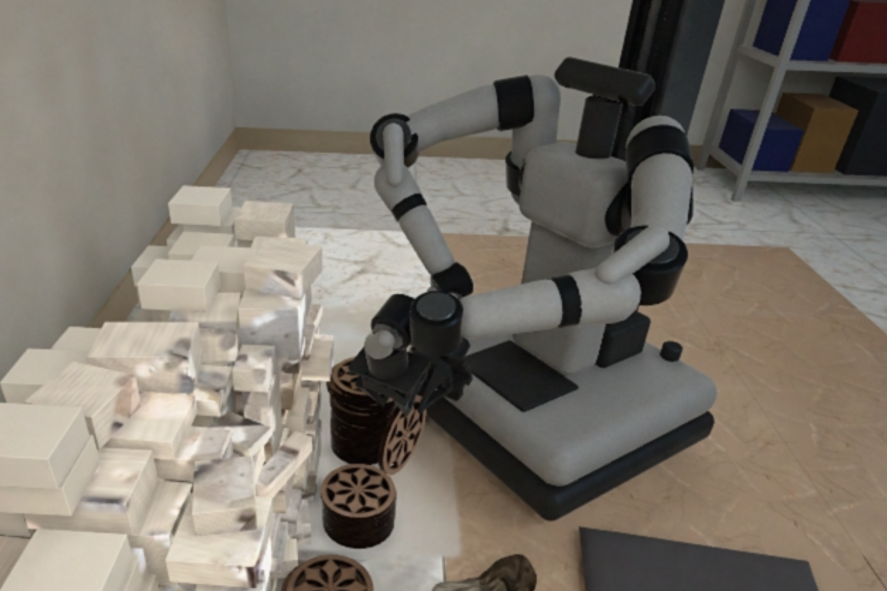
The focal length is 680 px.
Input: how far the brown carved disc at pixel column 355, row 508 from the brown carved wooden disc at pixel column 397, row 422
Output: 23.3 cm
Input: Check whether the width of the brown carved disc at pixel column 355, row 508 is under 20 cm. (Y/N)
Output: Y
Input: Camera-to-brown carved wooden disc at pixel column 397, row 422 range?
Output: 104.4 cm
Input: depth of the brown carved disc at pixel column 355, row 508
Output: 119.4 cm
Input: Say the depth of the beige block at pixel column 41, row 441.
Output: 69.7 cm
